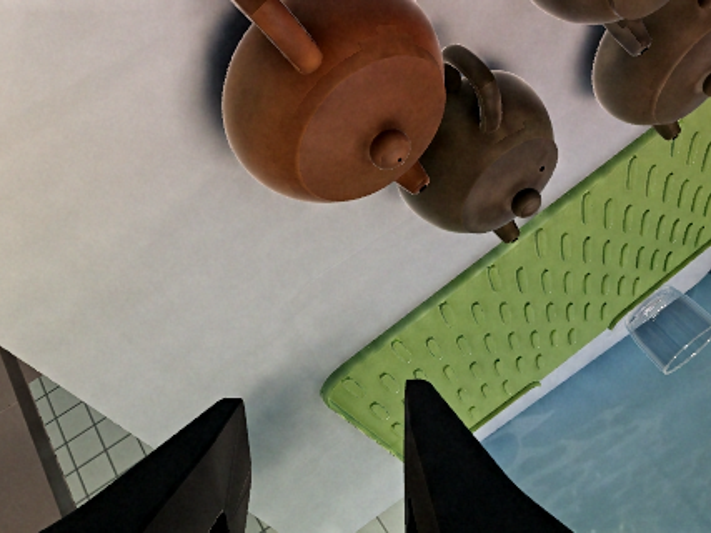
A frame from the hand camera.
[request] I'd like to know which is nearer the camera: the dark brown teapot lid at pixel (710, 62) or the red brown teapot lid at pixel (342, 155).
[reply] The red brown teapot lid.
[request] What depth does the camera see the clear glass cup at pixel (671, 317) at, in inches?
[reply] 27.3 in.
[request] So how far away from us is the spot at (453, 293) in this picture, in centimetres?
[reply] 45.3 cm.
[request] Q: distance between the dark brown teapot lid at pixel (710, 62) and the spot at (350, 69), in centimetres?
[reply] 20.4 cm.
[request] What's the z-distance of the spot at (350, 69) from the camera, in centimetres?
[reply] 20.7 cm.
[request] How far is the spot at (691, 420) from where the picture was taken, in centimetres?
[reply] 76.0 cm.
